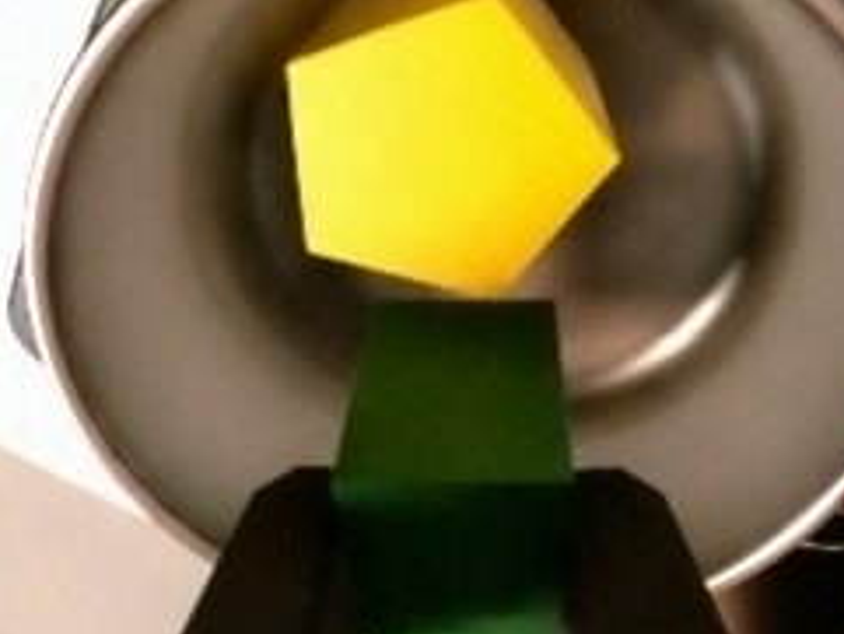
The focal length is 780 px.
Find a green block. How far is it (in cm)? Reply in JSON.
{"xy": [443, 495], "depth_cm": 8.2}
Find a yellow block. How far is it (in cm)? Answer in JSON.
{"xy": [502, 124], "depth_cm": 8.6}
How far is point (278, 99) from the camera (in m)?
0.13
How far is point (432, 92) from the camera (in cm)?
8.4
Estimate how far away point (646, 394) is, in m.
0.16
